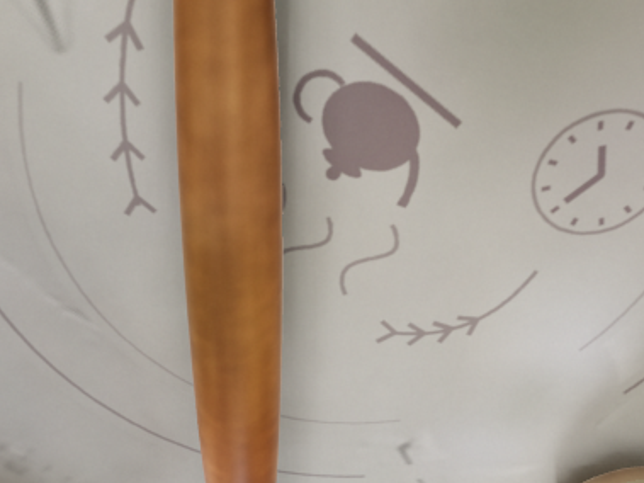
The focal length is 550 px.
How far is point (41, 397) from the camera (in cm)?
20.5
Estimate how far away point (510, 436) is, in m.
0.213
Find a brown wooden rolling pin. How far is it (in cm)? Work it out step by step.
Position in the image: (231, 211)
Edges: (176, 158), (281, 154)
Apparent size = sqrt((281 - 176)**2 + (158 - 154)**2) = 105 px
Actual size ~ 2.6 cm
Depth = focal length * actual size / apparent size = 550 * 2.6 / 105 = 13.6 cm
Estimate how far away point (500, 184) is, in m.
0.163
